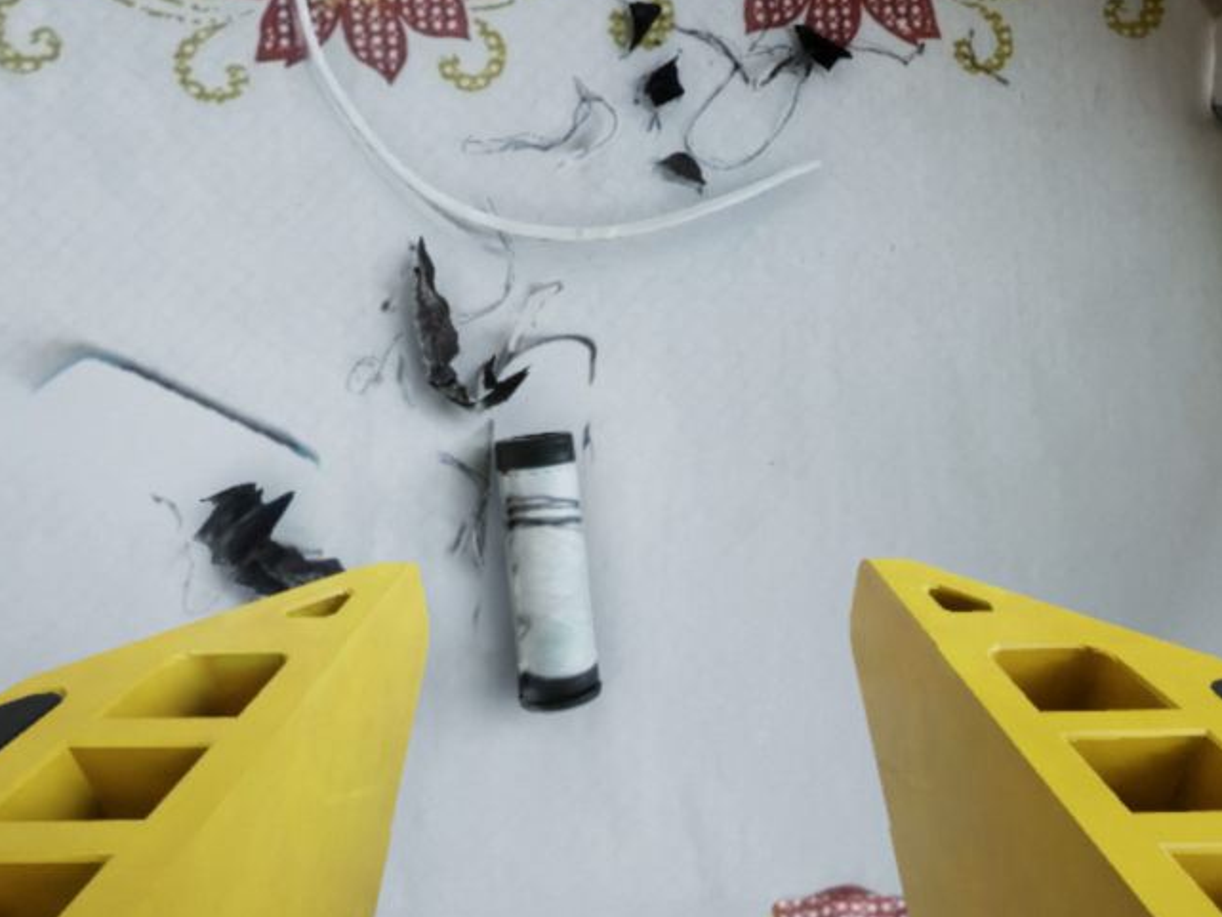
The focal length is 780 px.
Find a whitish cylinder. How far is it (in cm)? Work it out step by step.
Position in the image: (534, 565)
Edges: (534, 435), (562, 712)
Span in pixels = sqrt((562 - 534)**2 + (712 - 435)**2) = 278 px
Actual span ~ 6.1 cm
Depth = focal length * actual span / span in pixels = 780 * 6.1 / 278 = 17.1 cm
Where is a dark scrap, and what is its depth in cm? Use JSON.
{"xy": [433, 334], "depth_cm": 18.7}
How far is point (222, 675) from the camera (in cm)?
7.2
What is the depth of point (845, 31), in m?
0.206
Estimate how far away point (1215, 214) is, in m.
0.211
